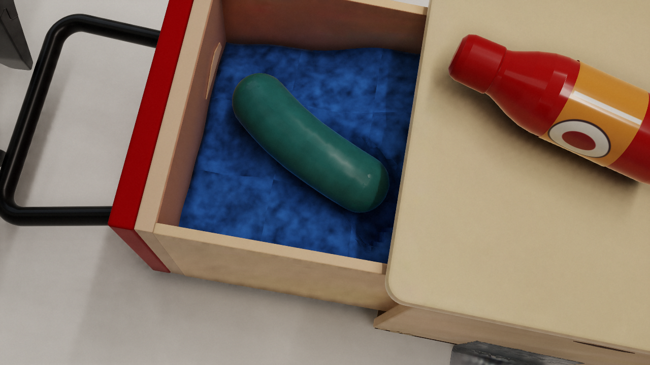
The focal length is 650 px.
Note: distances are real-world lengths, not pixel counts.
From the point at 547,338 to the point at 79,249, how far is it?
21.3 centimetres

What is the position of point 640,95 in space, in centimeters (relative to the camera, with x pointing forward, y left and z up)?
(21.0, -10.3, 2.9)

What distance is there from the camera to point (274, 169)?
0.267 metres

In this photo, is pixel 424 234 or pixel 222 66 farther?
pixel 222 66

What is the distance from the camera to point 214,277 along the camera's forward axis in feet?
0.965

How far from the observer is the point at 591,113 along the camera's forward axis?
0.208 meters

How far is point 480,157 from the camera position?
0.230 meters

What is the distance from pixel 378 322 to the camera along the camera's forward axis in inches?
11.62

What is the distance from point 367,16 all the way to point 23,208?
0.159 metres

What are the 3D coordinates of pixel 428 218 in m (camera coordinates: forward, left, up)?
(0.221, -0.036, -0.012)

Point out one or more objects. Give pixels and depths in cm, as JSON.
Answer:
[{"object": "green toy cucumber", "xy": [363, 189], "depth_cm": 24.7}, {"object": "drawer", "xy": [151, 205], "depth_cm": 22.2}]

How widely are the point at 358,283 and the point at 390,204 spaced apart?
40mm

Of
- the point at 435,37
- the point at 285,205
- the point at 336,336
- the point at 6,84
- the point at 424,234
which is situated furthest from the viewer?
the point at 6,84

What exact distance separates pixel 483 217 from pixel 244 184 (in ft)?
0.324

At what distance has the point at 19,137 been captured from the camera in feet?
0.883

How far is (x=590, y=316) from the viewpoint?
21.6 cm

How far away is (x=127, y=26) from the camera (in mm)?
281

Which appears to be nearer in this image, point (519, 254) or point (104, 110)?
point (519, 254)
